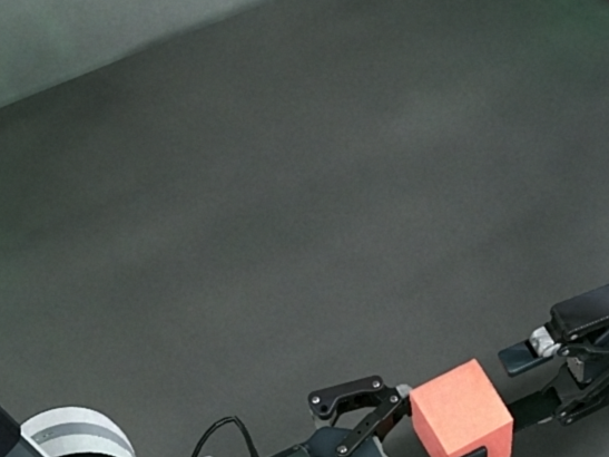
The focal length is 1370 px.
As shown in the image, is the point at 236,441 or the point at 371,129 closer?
the point at 236,441

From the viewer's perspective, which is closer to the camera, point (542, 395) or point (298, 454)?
point (298, 454)

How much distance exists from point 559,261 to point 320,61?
0.378 metres

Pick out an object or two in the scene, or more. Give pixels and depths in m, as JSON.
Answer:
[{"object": "coral block", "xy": [475, 409], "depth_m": 1.000}]

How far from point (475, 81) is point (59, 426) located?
759mm

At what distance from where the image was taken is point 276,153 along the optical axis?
1504 millimetres

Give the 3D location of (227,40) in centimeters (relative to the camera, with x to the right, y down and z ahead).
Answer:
(-8.8, -21.7, 160.5)

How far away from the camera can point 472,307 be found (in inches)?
53.82

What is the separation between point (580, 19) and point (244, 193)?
442 mm

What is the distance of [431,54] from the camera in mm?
1562

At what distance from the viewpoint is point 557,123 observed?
4.881ft

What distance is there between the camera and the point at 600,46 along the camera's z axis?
1543 millimetres

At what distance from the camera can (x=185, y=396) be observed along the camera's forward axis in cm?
134.4

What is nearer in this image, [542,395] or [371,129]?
[542,395]

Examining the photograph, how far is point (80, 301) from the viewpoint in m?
1.420

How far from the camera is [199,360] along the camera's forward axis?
1365mm

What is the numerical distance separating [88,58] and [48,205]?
207 millimetres

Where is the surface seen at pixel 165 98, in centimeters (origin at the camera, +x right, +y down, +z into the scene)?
(-15.6, -14.6, 156.4)
